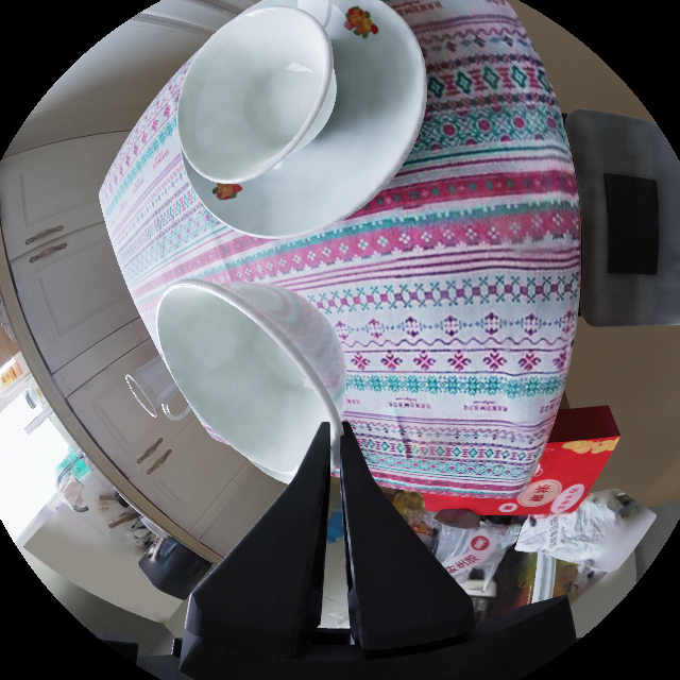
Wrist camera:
if the hand moves 20 cm straight ahead, does it still fall short of the clear mug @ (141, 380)
A. Yes
B. No
Answer: B
Looking at the image, how far left or right of the fingertips is the clear mug?
A. right: 27.5 cm
B. left: 27.5 cm
Answer: B
